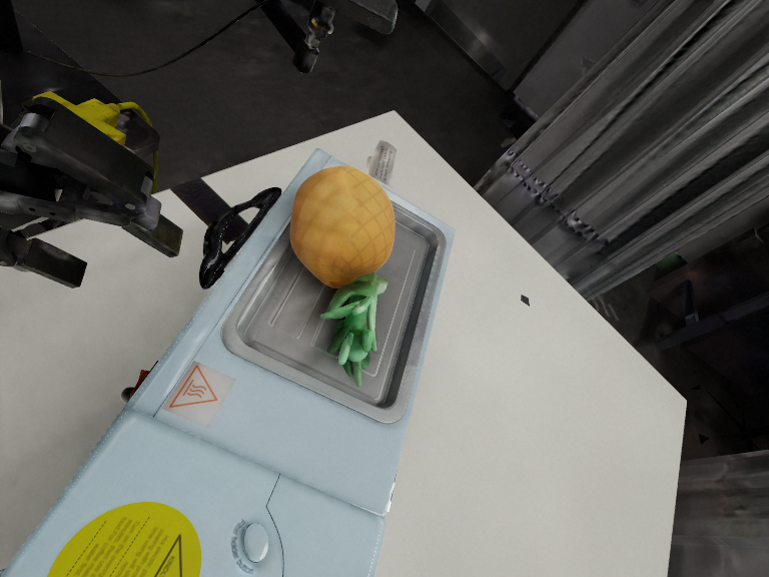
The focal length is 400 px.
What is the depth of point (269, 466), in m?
0.254
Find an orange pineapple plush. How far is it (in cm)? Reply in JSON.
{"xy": [326, 243], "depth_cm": 29.7}
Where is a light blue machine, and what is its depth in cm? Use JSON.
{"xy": [270, 474], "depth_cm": 24.8}
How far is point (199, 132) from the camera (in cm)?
164.5
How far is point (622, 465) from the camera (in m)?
0.682
